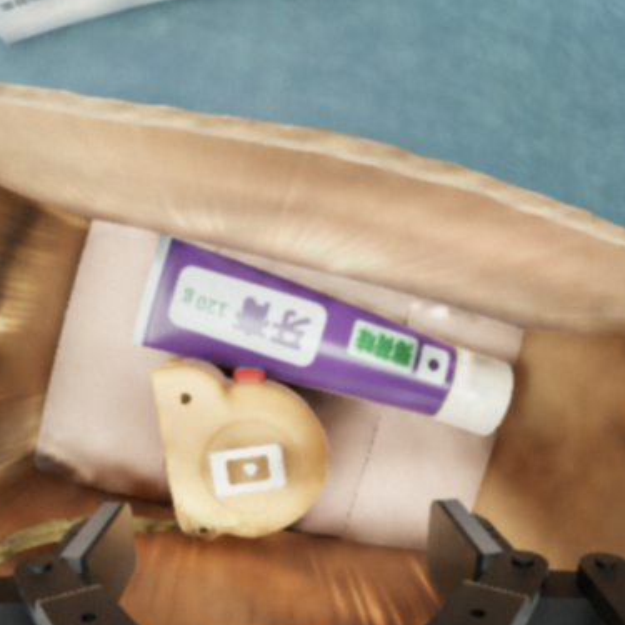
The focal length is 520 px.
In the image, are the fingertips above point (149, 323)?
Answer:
no
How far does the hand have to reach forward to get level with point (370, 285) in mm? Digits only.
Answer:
95
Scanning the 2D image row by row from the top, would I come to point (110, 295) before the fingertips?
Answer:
yes
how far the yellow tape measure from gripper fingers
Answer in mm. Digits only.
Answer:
57
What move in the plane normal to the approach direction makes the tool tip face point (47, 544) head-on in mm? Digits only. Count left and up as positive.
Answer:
84, -20
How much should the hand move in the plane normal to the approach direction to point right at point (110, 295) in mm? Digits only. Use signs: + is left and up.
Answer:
75, 68
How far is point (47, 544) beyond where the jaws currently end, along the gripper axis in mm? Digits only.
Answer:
19
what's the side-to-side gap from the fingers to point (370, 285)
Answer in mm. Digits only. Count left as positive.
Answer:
-41
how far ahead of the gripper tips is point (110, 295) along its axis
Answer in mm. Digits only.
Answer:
85
